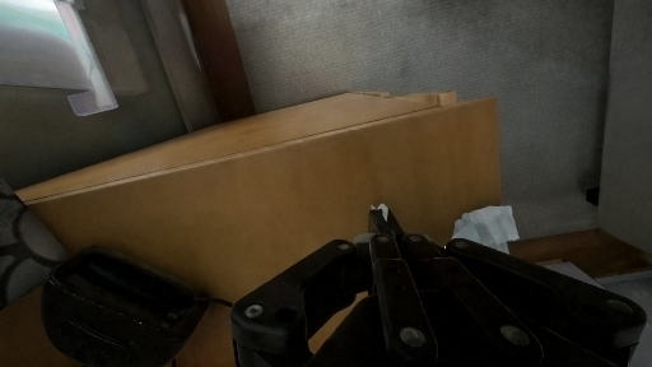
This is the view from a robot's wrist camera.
Looking through the camera, point (557, 280) is about 93 millimeters away.
Along the camera's viewing axis, the black electronic gadget at (79, 309) is 166 millimeters out.
Looking at point (108, 249) and point (641, 185), the camera sits closer to point (108, 249).
From the viewpoint of this photo, point (84, 307) is 165 millimeters away.
The z-distance from the camera to point (278, 305) is 83 millimeters.
The estimated distance from the black electronic gadget at (79, 309) to point (638, 198) is 1191 millimeters.
The depth of point (340, 186) is 192 millimeters.
